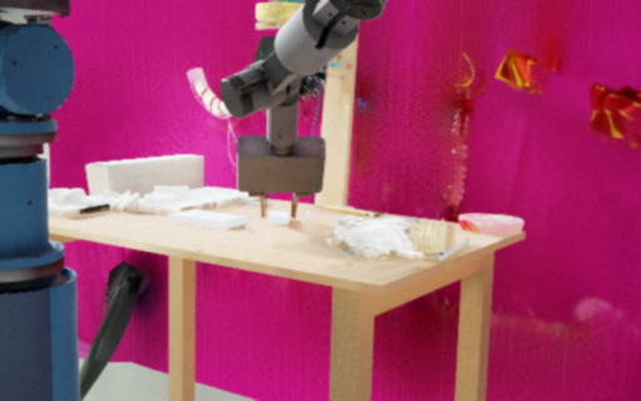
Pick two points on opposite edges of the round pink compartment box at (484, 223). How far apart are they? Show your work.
Physical span: about 10.4 cm
Edges: (459, 223), (524, 223)
Span in pixels = 524 - 459 = 65 px
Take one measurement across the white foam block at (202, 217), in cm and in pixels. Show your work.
Physical span: about 12.8 cm
Edges: (170, 213), (244, 224)
Span in pixels = sqrt((244 - 170)^2 + (224 - 213)^2) = 75 px
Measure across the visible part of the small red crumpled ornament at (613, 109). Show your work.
Physical span: about 7.9 cm
Edges: (611, 137), (616, 90)
Span in pixels = sqrt((616 - 611)^2 + (137 - 90)^2) = 47 px
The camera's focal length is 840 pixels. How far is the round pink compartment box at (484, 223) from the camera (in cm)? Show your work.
Distance from the camera = focal length * physical span / span in pixels = 840 * 10.4 / 65 = 134.4 cm
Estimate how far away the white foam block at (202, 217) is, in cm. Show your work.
Distance from the camera = focal length * physical span / span in pixels = 840 * 12.8 / 75 = 143.4 cm
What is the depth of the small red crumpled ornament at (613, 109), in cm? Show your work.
Distance from the camera = focal length * physical span / span in pixels = 840 * 7.9 / 47 = 141.2 cm
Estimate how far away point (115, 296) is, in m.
2.097
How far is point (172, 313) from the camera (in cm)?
180.2
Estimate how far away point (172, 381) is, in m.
1.823
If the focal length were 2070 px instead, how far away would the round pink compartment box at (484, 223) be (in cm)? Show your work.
Distance from the camera = focal length * physical span / span in pixels = 2070 * 10.4 / 65 = 331.2 cm
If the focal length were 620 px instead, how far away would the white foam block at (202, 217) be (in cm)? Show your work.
Distance from the camera = focal length * physical span / span in pixels = 620 * 12.8 / 75 = 105.8 cm
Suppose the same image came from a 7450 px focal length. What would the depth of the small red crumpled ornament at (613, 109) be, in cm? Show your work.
Distance from the camera = focal length * physical span / span in pixels = 7450 * 7.9 / 47 = 1252.2 cm
